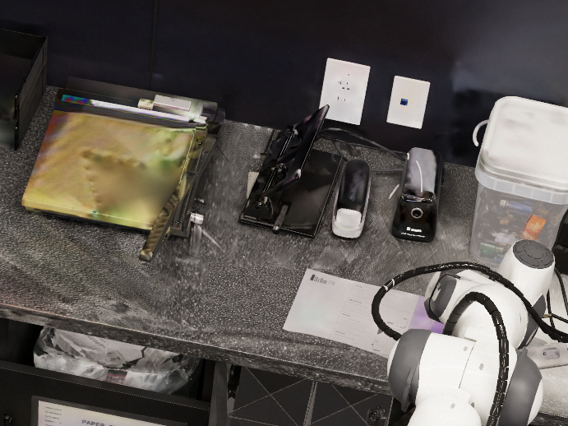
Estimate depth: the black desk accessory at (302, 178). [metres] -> About 3.80 m.
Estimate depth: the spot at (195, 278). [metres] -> About 3.59 m.
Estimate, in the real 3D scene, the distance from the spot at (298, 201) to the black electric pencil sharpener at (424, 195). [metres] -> About 0.25 m.
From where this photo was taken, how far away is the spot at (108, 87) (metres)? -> About 3.87 m.
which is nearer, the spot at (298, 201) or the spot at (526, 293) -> The spot at (526, 293).
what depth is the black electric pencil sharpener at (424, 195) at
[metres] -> About 3.67 m.
